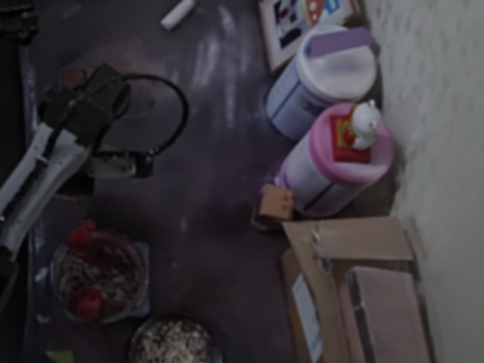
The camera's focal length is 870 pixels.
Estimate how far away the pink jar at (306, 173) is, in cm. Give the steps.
Actual size ≈ 12.3 cm
Edge pixels: (288, 155), (340, 208)
Size in the image = √((340 − 288)² + (208 − 155)²) = 74 px
Depth = focal length × actual size / size in the image = 870 × 12.3 / 74 = 144.6 cm
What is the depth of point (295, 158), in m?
1.403
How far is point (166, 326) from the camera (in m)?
1.337
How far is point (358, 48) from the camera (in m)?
1.386
